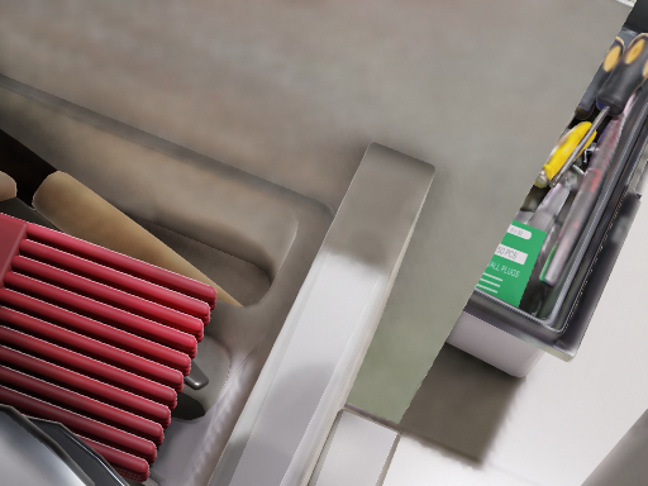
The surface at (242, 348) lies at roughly 251 mm from the camera.
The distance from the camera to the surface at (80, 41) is 260 mm.
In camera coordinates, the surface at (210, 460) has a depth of 237 mm.
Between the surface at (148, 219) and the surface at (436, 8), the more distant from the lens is the surface at (148, 219).
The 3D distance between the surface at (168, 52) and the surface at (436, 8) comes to 63 mm.
